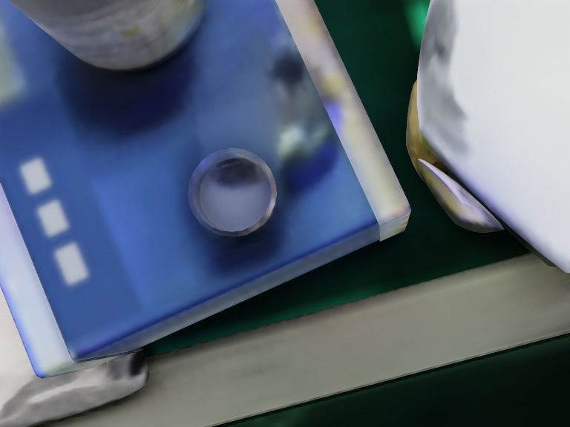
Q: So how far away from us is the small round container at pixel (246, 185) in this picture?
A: 15.9 inches
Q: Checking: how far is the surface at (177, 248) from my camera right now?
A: 16.1 inches
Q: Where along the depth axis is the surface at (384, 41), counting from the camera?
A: 20.6 inches
